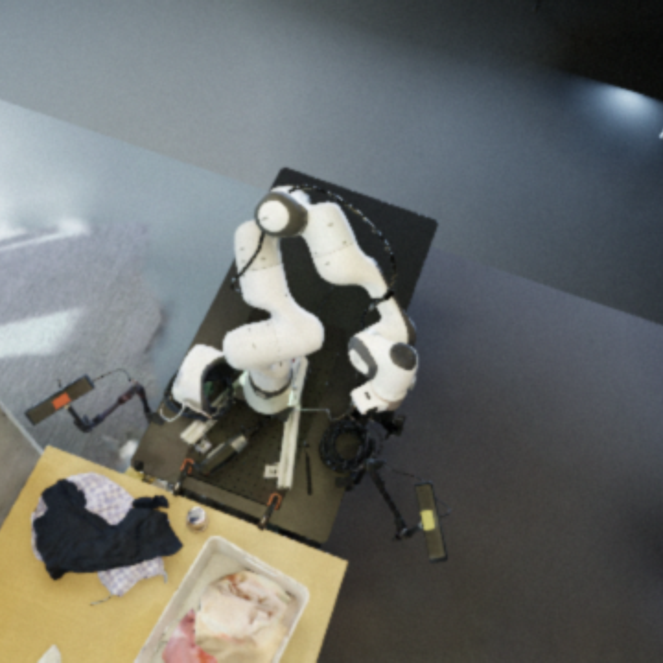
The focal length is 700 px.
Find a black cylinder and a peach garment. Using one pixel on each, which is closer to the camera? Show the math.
Black cylinder: pixel (207, 466), depth ≈ 194.4 cm
Peach garment: pixel (251, 634), depth ≈ 170.7 cm
Comparison: 170.7 < 194.4
Closer to the camera: peach garment
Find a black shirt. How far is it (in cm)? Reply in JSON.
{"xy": [148, 535], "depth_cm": 182.1}
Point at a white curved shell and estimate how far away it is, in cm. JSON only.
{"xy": [197, 389], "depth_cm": 193.2}
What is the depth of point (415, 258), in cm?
238.0
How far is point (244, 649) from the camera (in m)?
1.717
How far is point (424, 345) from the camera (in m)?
3.131
